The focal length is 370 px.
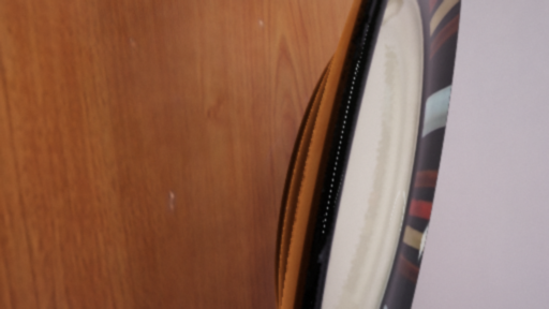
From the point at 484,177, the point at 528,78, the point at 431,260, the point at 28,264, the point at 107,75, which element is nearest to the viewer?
the point at 28,264

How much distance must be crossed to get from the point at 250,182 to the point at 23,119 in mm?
126

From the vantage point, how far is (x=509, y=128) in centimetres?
34.9

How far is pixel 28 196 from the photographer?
0.441 ft

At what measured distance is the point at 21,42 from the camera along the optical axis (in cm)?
13.5

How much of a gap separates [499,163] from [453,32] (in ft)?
0.697

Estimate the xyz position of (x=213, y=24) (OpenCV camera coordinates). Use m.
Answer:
(-0.035, -0.075, 0.211)

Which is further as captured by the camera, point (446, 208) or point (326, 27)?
point (446, 208)

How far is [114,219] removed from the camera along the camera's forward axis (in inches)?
6.28

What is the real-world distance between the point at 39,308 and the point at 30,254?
20 mm

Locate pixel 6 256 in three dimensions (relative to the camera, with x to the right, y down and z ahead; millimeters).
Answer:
(-93, 36, 129)

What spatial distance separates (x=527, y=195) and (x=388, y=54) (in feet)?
0.906

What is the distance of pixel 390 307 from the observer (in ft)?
0.693

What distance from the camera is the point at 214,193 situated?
20.6 cm

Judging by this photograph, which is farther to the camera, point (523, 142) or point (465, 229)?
point (465, 229)

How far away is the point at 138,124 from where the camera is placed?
6.73 inches

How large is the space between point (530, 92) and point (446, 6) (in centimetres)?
22.0

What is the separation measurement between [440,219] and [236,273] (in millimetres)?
264

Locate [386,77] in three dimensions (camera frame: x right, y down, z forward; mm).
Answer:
(49, -34, 161)

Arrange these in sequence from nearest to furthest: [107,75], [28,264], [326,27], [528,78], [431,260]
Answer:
[28,264] < [107,75] < [326,27] < [528,78] < [431,260]

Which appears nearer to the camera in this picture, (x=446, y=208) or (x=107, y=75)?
(x=107, y=75)

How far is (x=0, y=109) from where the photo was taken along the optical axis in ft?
0.423

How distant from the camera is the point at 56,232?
0.141 meters
